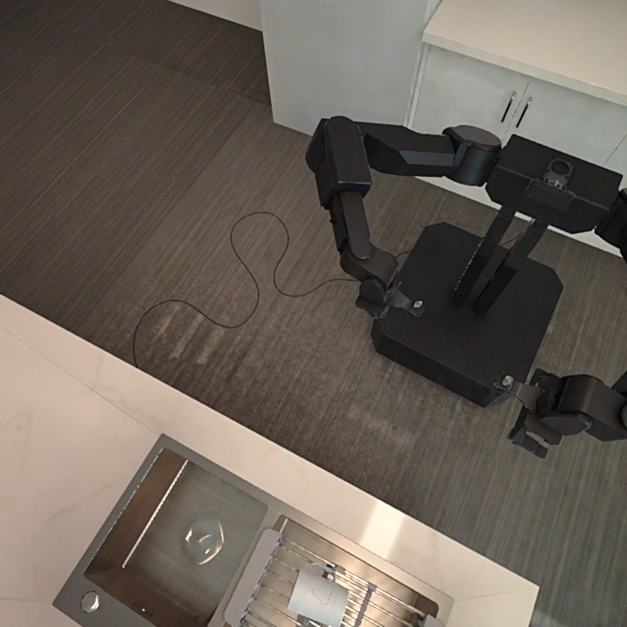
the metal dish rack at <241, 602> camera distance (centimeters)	97.8
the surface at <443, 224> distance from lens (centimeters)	202.7
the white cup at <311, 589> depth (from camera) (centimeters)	97.3
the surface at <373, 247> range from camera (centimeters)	93.6
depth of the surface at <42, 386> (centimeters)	119.1
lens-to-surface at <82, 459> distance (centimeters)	111.4
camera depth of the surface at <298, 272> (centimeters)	222.6
